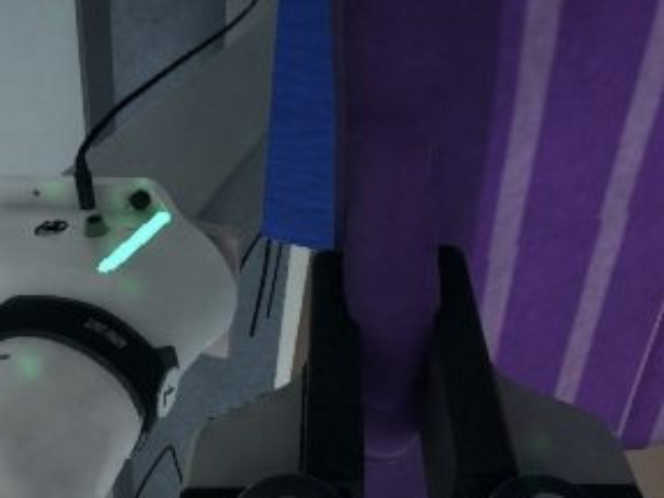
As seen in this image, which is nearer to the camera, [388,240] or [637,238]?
[388,240]

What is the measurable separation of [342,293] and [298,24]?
0.132m

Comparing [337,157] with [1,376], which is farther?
[1,376]

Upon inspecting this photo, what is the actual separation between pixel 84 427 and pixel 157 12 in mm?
896

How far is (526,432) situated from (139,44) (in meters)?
1.181

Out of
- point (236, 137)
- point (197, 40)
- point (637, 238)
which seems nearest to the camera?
point (637, 238)

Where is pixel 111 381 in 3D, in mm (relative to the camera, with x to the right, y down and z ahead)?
(-132, 79, 394)

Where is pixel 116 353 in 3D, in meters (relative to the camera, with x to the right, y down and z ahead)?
(-0.131, 0.064, 0.400)

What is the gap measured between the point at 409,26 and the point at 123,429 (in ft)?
1.196

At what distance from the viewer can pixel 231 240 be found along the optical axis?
1.693ft

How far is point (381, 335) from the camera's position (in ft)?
0.264

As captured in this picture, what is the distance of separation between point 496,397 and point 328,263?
30mm

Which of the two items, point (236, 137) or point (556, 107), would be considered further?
point (236, 137)

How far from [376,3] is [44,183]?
47.0 centimetres

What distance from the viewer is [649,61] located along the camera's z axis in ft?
0.358

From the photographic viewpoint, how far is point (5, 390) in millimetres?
356

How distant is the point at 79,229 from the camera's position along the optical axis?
0.479 meters

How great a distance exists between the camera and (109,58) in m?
1.149

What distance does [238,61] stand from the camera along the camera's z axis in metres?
0.873

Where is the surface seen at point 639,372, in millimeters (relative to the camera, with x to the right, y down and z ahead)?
(75, 30, 160)

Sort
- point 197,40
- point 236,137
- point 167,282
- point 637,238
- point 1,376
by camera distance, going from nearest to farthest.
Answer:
point 637,238 → point 1,376 → point 167,282 → point 236,137 → point 197,40

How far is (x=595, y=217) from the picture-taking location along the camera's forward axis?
0.124 meters

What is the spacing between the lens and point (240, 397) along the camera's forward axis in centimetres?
154.8
